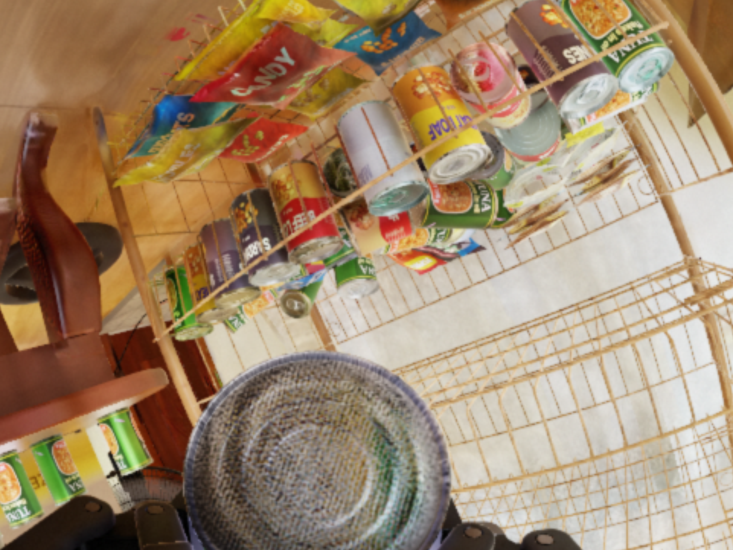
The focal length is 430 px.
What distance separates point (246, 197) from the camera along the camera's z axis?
1.366 ft

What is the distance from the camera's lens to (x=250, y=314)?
0.579 meters

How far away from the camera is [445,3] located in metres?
0.531

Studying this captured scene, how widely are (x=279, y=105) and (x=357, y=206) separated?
0.981 feet

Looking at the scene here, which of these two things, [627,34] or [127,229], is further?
[127,229]

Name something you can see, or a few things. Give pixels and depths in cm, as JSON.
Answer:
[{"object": "dark purple-brown can", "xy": [541, 11], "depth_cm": 26.2}, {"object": "yellow bag", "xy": [191, 150], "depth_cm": 52.5}, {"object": "copper-brown wire rack", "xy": [698, 73], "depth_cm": 21.9}, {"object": "yellow meat can", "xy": [430, 122], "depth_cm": 30.8}]

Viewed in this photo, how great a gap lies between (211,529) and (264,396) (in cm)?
4.2

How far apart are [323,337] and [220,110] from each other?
1.481 ft

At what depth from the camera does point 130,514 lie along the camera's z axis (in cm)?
9.5

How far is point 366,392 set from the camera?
0.396 feet

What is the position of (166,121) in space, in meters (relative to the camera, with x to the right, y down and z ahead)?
(-0.254, -0.202, 0.486)

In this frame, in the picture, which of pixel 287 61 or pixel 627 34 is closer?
pixel 627 34

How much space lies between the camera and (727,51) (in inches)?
13.03

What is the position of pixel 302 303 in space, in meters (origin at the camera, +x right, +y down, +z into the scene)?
(-0.103, 0.046, 0.679)

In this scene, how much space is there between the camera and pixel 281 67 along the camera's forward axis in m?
0.457

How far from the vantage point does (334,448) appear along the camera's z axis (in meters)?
0.110

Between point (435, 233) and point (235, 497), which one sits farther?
point (435, 233)

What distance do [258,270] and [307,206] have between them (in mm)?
77
